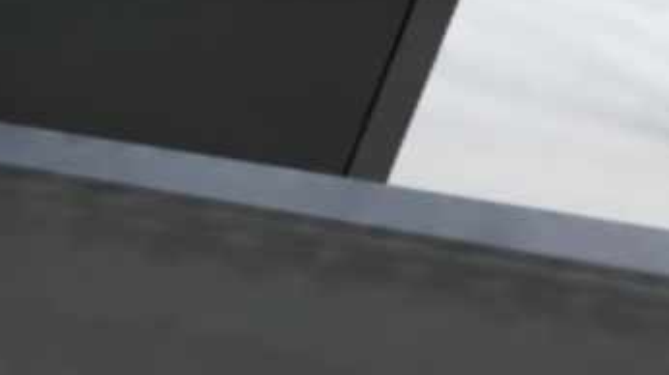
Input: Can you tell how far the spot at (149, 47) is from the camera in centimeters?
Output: 48.6
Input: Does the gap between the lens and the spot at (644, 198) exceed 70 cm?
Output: Yep.
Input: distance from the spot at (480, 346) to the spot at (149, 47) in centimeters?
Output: 11.8
